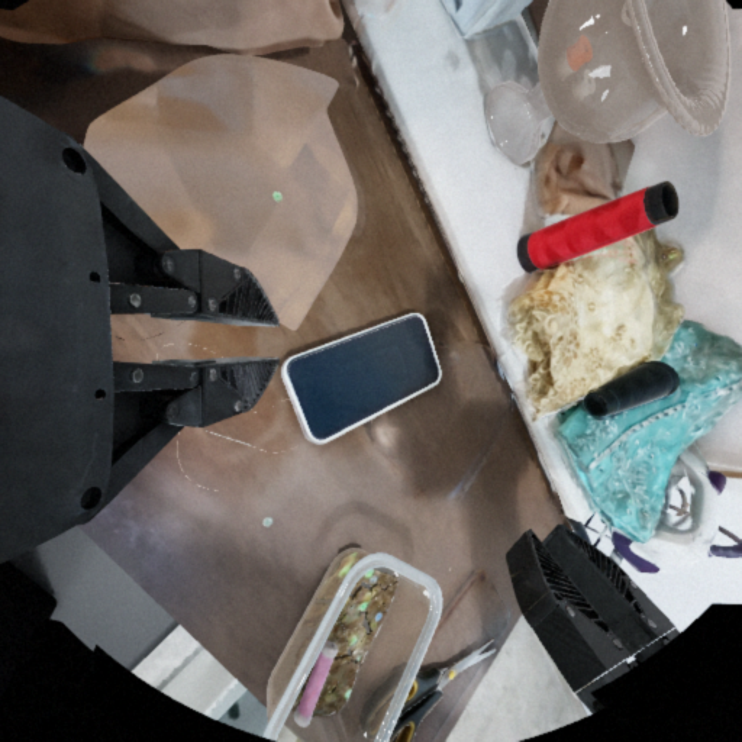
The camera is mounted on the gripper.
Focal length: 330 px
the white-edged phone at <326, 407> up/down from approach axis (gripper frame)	down by 56 mm
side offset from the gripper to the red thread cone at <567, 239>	right by 234 mm
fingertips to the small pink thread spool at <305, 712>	296 mm
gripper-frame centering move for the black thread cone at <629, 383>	right by 324 mm, then down by 44 mm
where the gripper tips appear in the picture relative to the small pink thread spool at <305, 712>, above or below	above
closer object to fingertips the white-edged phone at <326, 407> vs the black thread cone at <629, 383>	the white-edged phone
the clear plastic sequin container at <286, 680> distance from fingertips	252 mm
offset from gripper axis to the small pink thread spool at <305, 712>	right by 7 mm, then down by 292 mm
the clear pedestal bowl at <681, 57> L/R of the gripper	right
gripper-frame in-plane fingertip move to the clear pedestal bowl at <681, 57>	right by 318 mm, then up by 250 mm
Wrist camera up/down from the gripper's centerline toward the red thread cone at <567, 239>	up
